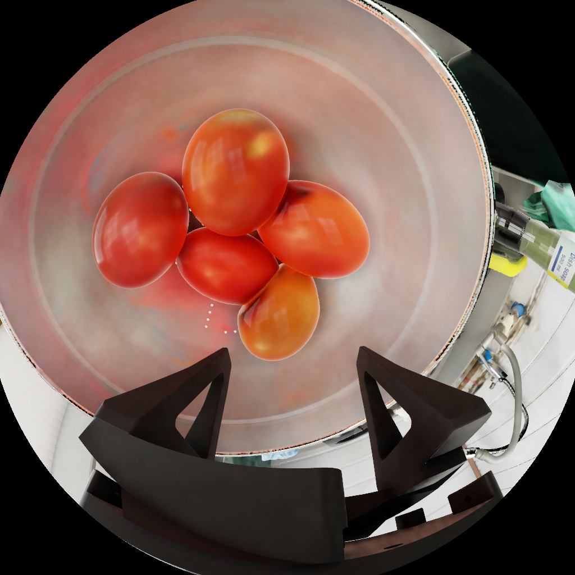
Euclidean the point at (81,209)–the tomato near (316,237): 140 millimeters
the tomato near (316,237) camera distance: 102 millimeters
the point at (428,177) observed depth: 64 millimeters
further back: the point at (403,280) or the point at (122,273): the point at (403,280)
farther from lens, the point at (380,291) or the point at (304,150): the point at (380,291)
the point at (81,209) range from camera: 72 millimeters
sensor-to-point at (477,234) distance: 59 millimeters
